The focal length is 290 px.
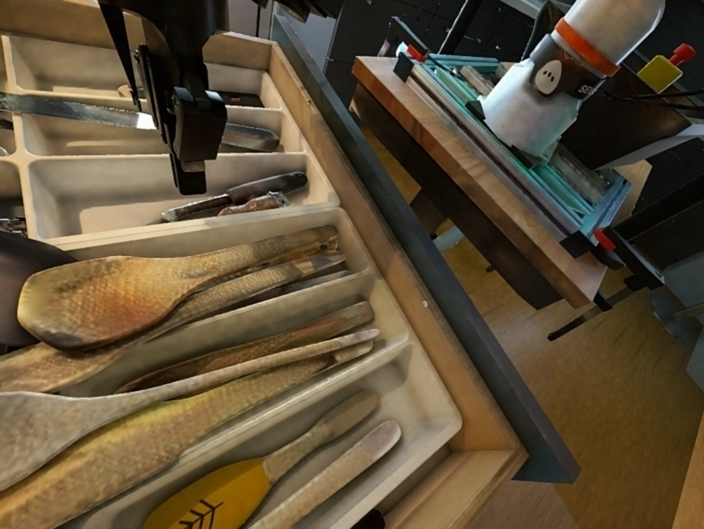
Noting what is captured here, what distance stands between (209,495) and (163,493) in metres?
0.032

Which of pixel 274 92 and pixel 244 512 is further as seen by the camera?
pixel 274 92

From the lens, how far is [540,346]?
4.862ft

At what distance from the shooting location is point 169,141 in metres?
0.239

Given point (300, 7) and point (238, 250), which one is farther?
point (238, 250)

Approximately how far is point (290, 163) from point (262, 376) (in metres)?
0.279

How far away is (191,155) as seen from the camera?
0.232 meters

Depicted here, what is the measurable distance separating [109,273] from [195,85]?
0.156 metres

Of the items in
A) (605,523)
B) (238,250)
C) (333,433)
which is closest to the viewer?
(333,433)

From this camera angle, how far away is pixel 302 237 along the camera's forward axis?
0.351 meters

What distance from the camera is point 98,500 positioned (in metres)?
0.176

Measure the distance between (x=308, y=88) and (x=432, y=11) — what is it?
4.907 ft

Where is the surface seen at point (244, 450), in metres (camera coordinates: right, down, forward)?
(-0.088, 0.157, 0.252)

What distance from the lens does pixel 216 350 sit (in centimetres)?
28.5

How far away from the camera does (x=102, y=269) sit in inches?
9.43

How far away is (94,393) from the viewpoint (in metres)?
0.241

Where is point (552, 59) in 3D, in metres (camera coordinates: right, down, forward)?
(0.306, -0.311, 0.414)
